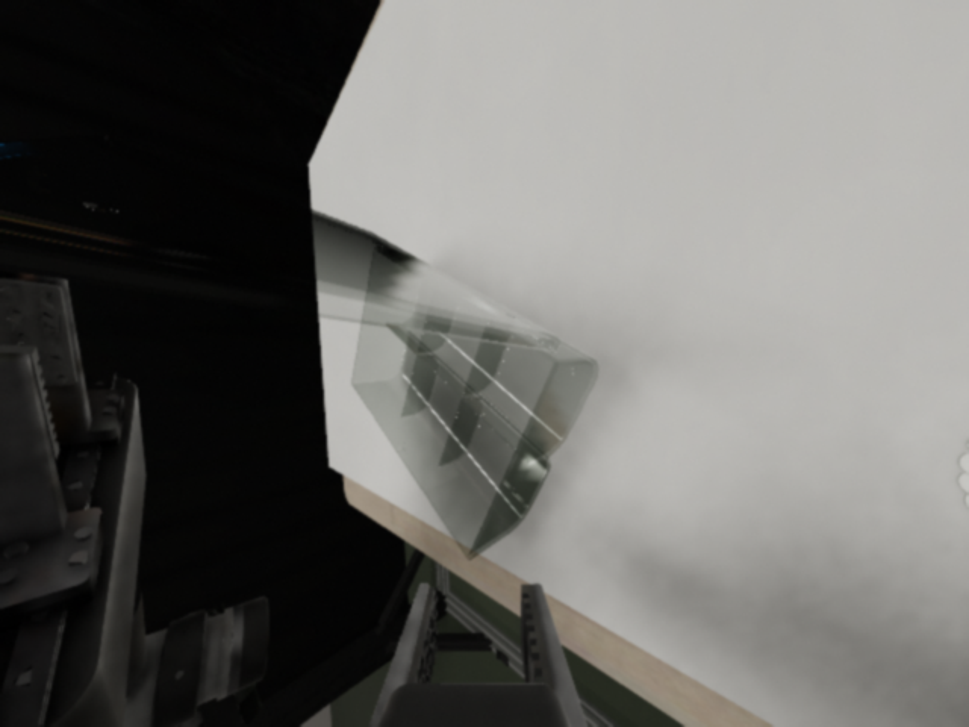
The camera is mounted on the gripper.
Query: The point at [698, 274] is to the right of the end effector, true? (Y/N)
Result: Y
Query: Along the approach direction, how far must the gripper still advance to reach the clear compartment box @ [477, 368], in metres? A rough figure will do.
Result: About 0.08 metres.
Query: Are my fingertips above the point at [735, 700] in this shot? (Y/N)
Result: Y.
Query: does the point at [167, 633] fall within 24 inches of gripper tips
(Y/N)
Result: Y
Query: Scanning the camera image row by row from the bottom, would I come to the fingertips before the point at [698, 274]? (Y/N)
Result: Y.
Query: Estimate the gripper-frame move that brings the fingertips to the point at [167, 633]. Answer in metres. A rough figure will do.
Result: Move the gripper 0.23 metres left, 0.11 metres down and 0.11 metres forward.
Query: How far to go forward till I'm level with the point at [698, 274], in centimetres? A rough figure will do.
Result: The point at [698, 274]: 2 centimetres.
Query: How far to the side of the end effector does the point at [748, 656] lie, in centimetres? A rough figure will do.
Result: Probably 10 centimetres right.
